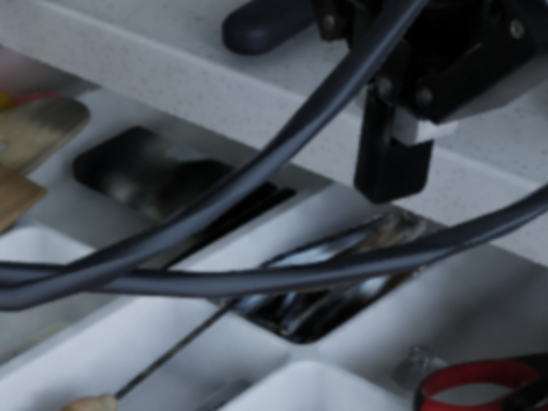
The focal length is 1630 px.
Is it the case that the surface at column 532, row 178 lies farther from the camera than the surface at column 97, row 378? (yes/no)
No.

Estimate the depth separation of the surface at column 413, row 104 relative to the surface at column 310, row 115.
21.2 cm.

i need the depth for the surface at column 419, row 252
27.7 cm.

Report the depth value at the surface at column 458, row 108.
45.2 cm.

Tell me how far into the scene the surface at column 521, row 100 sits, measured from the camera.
75.7 cm.

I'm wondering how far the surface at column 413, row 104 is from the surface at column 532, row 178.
22.8 cm.

